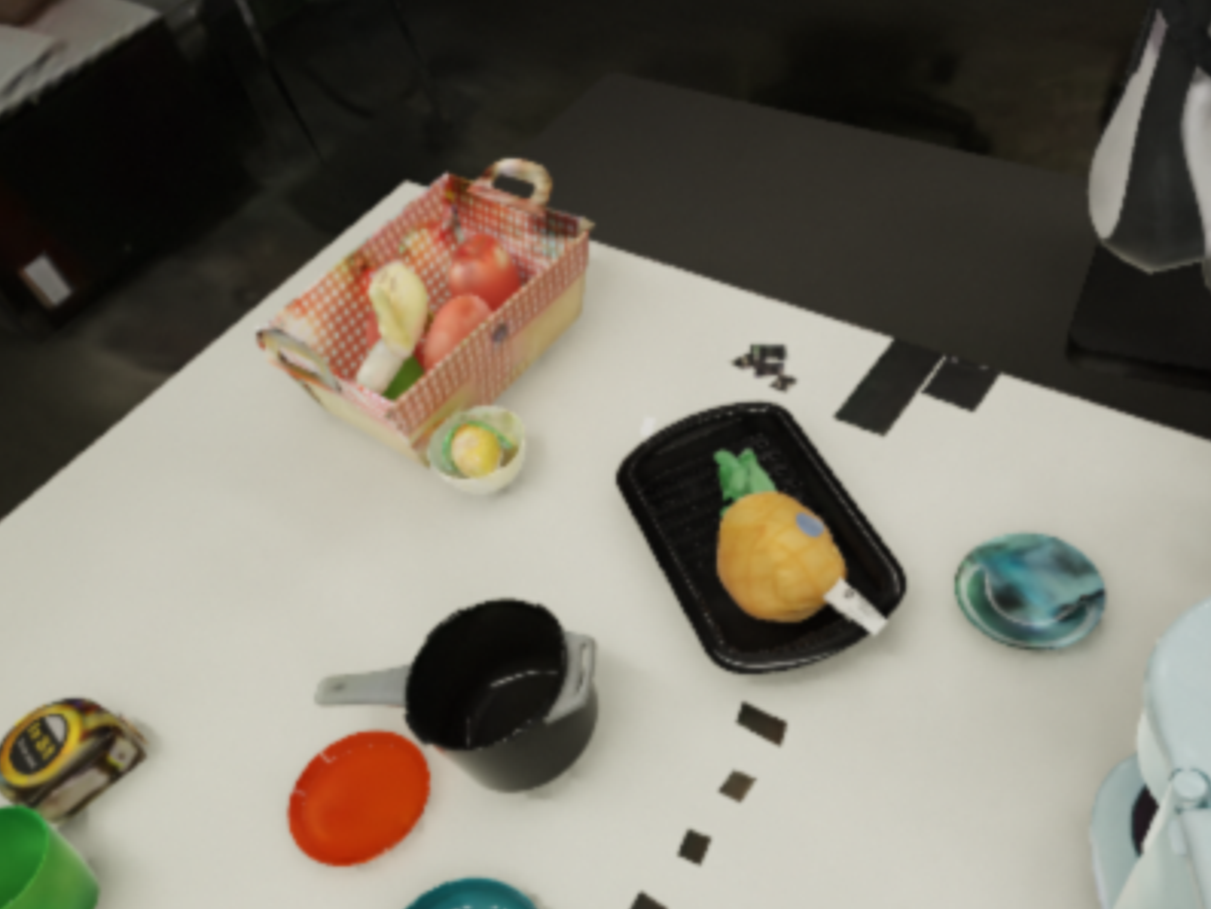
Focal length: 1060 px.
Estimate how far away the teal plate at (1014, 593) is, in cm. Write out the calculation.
Physical size: about 10.3 cm
Edges: (955, 591), (1103, 591)
Size in pixels = 1103 - 955 = 148 px
Distance = focal length * physical size / size in pixels = 1060 * 10.3 / 148 = 73.8 cm
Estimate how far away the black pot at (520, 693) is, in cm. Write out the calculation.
Physical size: about 11.1 cm
Edges: (436, 748), (511, 598)
Size in pixels = sqrt((511 - 436)^2 + (748 - 598)^2) = 168 px
Distance = focal length * physical size / size in pixels = 1060 * 11.1 / 168 = 70.0 cm
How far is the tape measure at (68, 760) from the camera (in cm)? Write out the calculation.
Physical size: about 7.7 cm
Edges: (30, 713), (97, 796)
Size in pixels = sqrt((97 - 30)^2 + (796 - 713)^2) = 107 px
Distance = focal length * physical size / size in pixels = 1060 * 7.7 / 107 = 76.3 cm
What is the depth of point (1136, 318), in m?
0.88
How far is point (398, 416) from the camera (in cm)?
83.5
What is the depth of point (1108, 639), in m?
0.74
